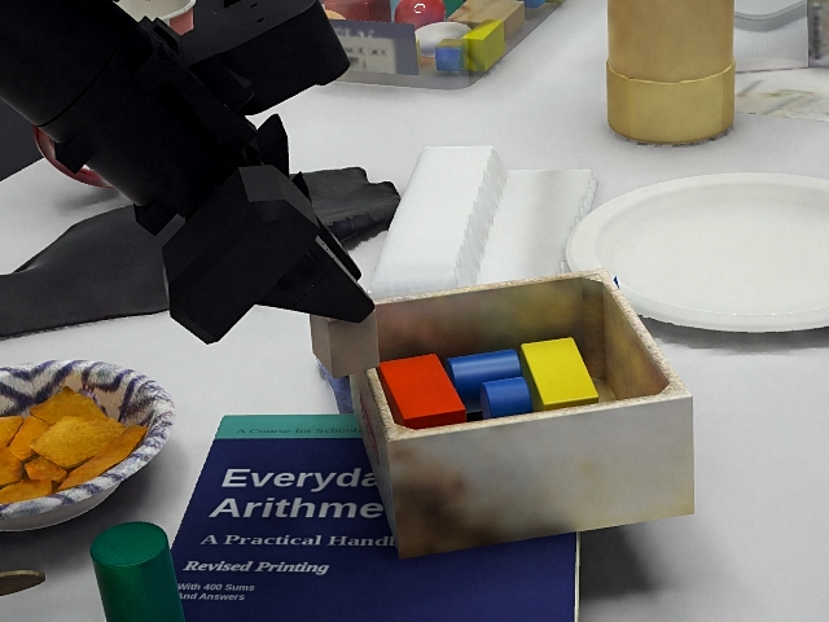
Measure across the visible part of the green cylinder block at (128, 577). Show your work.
True size: about 3.0 cm
Edges: (97, 584), (173, 568)
Size in pixels = sqrt((173 - 97)^2 + (584 - 568)^2) = 78 px
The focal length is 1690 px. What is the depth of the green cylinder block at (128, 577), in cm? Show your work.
Distance = focal length * true size / size in pixels = 1690 * 3.0 / 78 = 65.0 cm
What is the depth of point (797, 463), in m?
0.851
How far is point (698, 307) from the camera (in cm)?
100.1
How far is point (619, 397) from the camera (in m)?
0.827
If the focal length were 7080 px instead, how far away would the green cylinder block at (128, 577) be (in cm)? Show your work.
Distance = focal length * true size / size in pixels = 7080 * 3.0 / 78 = 272.3 cm
